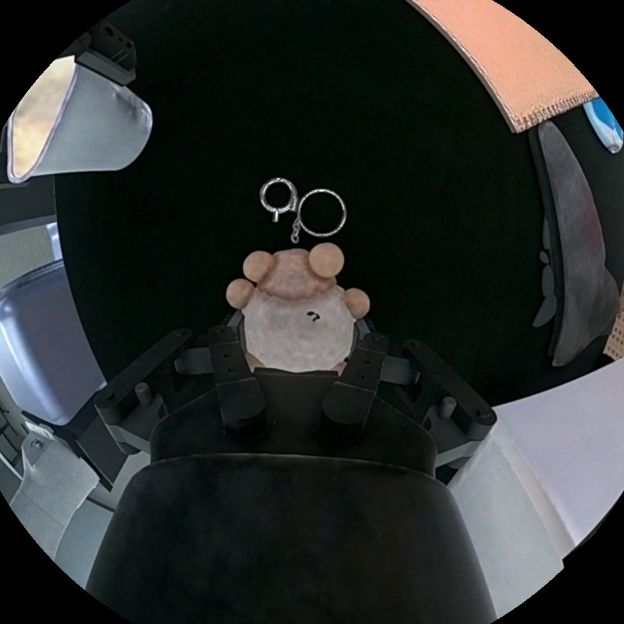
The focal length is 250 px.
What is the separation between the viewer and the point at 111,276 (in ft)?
0.484

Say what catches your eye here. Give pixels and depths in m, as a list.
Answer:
- white round container (110,134): 0.077 m

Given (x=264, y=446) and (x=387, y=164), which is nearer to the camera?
(x=264, y=446)

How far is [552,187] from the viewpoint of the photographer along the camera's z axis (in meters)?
0.109

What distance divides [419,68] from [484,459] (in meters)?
0.294

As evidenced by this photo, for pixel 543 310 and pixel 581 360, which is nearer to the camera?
pixel 543 310

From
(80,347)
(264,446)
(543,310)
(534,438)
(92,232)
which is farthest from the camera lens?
(80,347)

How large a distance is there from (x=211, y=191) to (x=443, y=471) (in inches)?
15.60

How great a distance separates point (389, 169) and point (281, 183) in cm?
6.5

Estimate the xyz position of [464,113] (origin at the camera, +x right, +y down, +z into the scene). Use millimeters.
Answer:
(105, -136, 108)

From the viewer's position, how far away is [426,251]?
14.7cm

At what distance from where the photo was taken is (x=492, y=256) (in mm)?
147

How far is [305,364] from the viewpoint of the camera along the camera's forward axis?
0.394 ft

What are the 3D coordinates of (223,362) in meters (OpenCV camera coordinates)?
(-0.030, 0.017, 0.078)

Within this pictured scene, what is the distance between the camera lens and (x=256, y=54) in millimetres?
93

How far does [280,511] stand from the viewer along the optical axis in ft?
0.065

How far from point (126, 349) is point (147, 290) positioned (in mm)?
66

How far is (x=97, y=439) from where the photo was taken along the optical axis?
0.982ft
